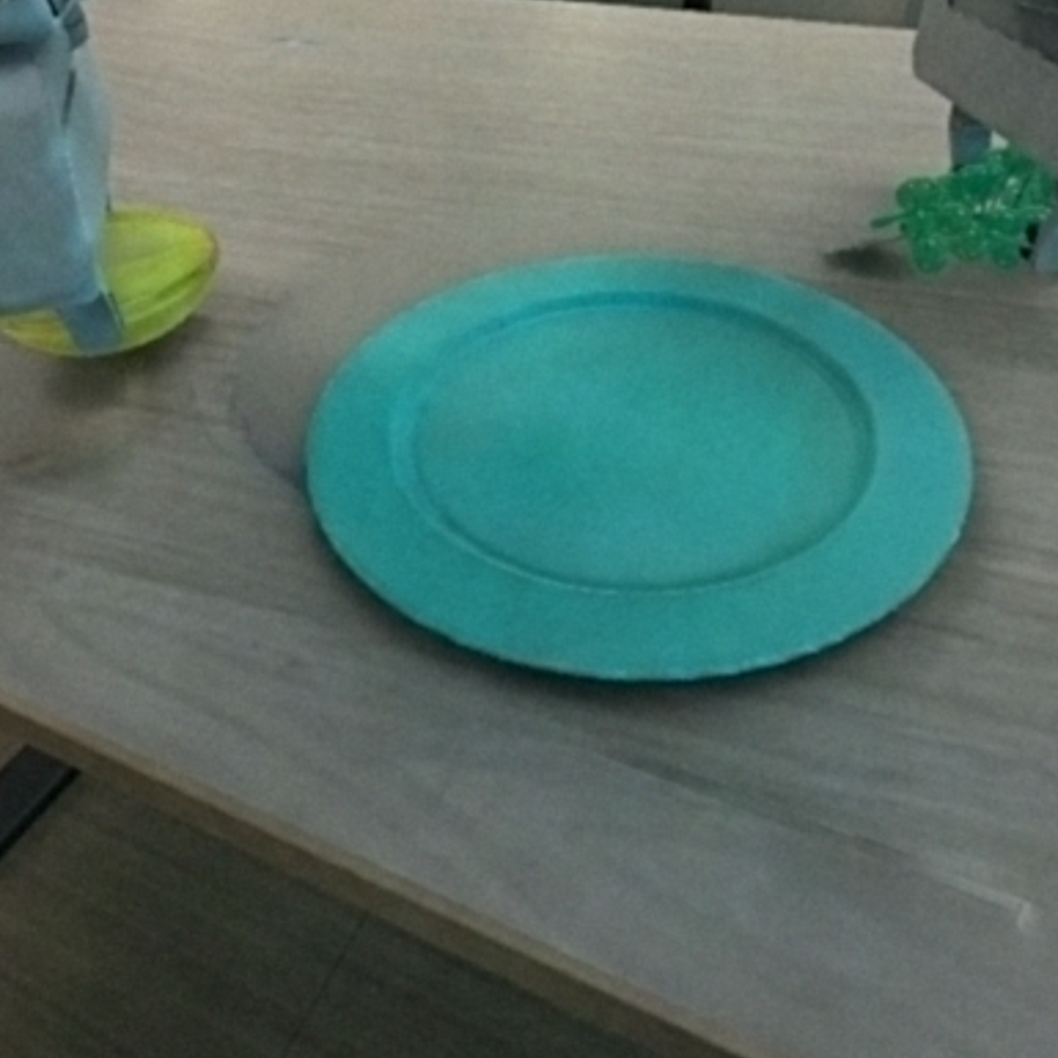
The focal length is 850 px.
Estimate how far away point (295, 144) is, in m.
0.58
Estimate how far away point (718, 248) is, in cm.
45.5
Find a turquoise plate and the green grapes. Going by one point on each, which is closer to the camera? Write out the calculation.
Turquoise plate: at (537, 454), depth ≈ 31.7 cm
Green grapes: at (930, 229), depth ≈ 41.3 cm
Depths: 31.7 < 41.3
Closer to the camera: turquoise plate
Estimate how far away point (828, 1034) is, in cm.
18.1
